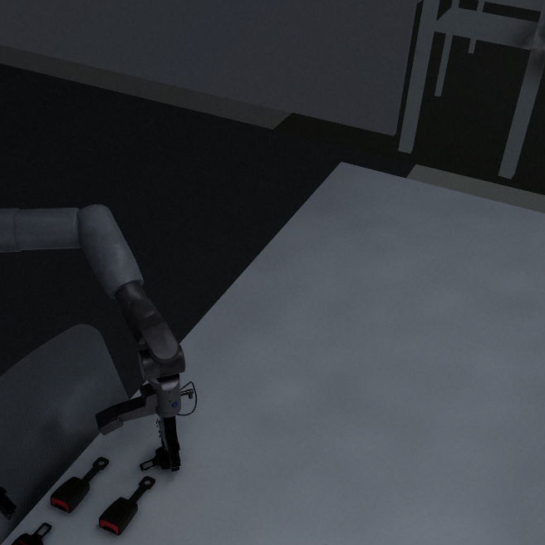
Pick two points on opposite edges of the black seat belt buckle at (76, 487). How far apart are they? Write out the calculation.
Actual size ≈ 15.5 cm
Edges: (57, 507), (106, 458)
Size in pixels = √((106 - 57)² + (507 - 458)²) = 69 px
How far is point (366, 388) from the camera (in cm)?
190.4
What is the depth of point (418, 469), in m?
1.702
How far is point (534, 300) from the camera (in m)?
2.248
